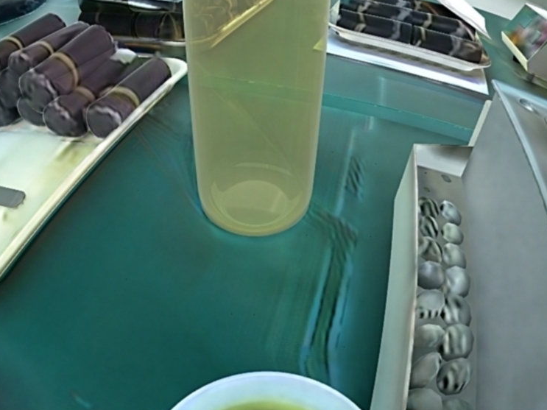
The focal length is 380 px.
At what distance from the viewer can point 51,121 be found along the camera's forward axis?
26.9 cm

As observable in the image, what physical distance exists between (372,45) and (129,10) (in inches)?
11.67

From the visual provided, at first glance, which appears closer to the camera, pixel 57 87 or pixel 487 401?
pixel 487 401

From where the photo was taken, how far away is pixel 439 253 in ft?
0.52

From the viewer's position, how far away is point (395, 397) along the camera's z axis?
0.11 metres

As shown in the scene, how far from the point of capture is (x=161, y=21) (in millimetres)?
384

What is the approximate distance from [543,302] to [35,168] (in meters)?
0.33

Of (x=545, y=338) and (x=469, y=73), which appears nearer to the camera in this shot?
(x=545, y=338)

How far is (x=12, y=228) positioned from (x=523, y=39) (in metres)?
0.63

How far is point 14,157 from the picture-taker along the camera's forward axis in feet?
0.89

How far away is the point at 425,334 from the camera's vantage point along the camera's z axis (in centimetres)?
12.9

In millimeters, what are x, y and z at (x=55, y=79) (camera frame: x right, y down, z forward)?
(-174, -104, 259)

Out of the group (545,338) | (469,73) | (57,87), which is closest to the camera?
(545,338)

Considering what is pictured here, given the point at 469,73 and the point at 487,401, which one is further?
the point at 469,73

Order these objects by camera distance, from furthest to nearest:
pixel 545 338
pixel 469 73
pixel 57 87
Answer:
1. pixel 469 73
2. pixel 57 87
3. pixel 545 338

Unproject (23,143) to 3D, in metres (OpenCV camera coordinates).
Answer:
(-0.223, -0.059, 0.285)

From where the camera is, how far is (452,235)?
16.8cm

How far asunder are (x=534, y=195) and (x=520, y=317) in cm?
4.3

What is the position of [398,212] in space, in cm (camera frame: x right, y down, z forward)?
(7.2, 0.4, 20.9)

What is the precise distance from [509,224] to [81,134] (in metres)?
0.29

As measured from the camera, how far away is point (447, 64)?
0.41 metres

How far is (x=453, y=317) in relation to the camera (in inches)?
5.36
